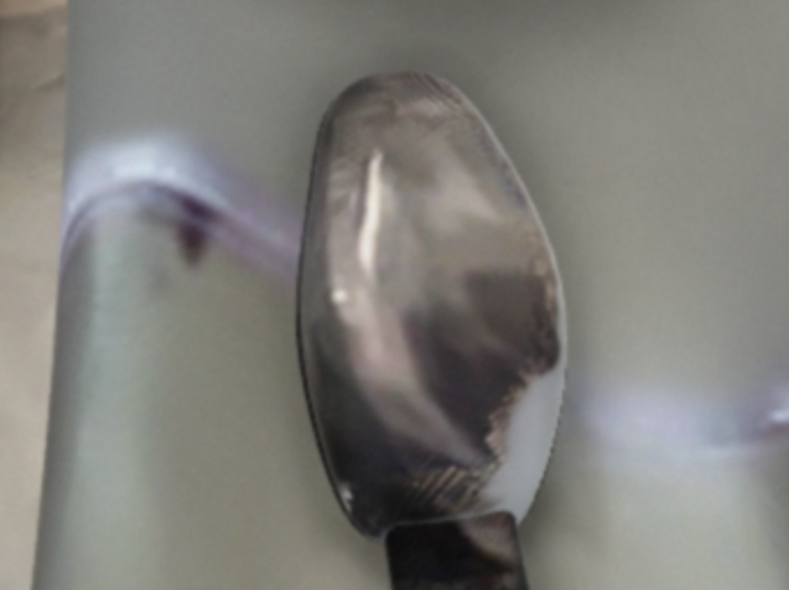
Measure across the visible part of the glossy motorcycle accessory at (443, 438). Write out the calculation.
True size ≈ 5.0 cm
Edge pixels: (315, 438), (555, 438)
Apparent size = 555 - 315 = 240 px
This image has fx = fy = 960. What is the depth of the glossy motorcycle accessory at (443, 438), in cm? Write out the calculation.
Distance = focal length * true size / apparent size = 960 * 5.0 / 240 = 20.0 cm
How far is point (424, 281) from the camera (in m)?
0.19
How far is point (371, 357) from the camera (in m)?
0.19
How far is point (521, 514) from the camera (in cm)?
20.8
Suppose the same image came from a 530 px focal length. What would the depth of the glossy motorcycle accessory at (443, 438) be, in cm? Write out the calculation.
Distance = focal length * true size / apparent size = 530 * 5.0 / 240 = 11.0 cm
